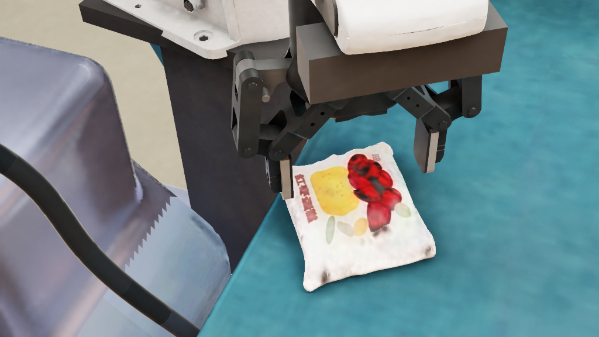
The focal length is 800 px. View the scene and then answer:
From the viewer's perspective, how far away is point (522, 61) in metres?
0.673

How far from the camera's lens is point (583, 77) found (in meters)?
0.656

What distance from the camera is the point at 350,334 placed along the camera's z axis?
1.614ft

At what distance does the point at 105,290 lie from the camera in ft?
2.336

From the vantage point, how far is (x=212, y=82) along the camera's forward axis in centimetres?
72.8

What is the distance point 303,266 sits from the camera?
0.529 m

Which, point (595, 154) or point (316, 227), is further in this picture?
point (595, 154)

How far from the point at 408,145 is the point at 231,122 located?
0.182 m

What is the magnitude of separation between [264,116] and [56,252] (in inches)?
8.51

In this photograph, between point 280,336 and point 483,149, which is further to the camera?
point 483,149

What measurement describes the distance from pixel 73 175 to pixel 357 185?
23.7 centimetres

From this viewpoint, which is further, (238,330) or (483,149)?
(483,149)

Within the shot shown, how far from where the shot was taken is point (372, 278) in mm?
521

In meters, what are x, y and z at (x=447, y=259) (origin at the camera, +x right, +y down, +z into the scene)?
(0.098, 0.060, 0.530)

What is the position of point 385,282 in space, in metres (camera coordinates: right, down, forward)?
(0.056, 0.074, 0.518)

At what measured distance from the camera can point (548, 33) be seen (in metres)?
0.698

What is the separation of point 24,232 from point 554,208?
382 mm
